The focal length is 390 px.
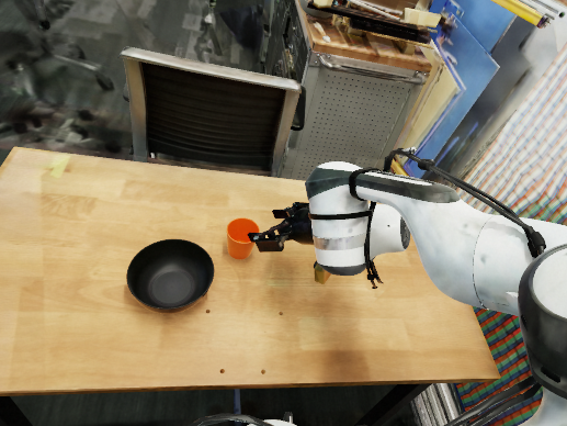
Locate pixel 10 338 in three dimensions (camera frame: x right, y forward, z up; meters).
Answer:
(-0.492, 0.794, -0.226)

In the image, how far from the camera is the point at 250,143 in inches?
48.09

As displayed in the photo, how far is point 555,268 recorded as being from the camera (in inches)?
10.71

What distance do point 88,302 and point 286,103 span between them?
0.66 m

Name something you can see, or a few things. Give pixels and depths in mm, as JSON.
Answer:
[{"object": "orange cup", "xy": [237, 244], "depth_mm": 929}, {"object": "black bowl", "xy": [182, 277], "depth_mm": 929}]

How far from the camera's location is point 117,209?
3.372 ft

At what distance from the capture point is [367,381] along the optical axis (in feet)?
2.78

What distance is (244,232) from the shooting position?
1002mm

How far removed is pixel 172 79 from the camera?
3.336 feet

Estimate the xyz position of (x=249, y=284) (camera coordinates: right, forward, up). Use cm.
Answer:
(-7.6, 95.2, -16.7)

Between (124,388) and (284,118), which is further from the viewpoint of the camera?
(284,118)

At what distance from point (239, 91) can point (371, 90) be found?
75.1 cm

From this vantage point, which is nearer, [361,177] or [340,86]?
[361,177]

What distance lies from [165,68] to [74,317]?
589mm

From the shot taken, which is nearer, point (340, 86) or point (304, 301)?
point (304, 301)

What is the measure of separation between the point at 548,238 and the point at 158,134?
109.4 cm

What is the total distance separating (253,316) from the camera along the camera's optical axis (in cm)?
90.1

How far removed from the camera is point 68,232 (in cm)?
96.1
